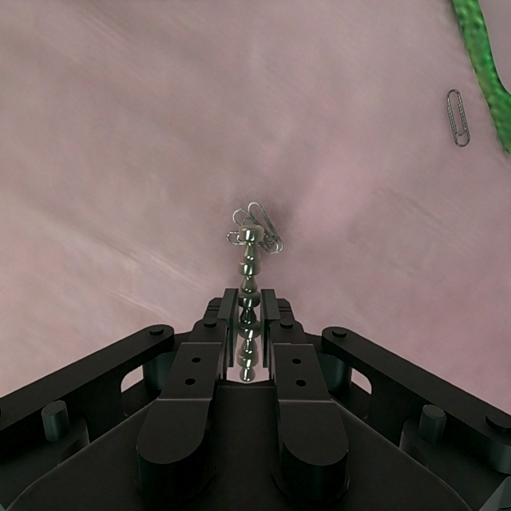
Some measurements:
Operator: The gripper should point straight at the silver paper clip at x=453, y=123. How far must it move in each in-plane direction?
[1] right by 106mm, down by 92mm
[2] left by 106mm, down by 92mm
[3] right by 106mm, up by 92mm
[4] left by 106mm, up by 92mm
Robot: 3
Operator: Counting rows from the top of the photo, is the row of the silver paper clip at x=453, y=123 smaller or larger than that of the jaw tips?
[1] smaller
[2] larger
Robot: 1
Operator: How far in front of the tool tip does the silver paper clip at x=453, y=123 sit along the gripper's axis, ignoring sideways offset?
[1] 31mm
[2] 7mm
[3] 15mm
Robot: 1
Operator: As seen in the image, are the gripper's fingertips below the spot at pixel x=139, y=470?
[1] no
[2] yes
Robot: 1
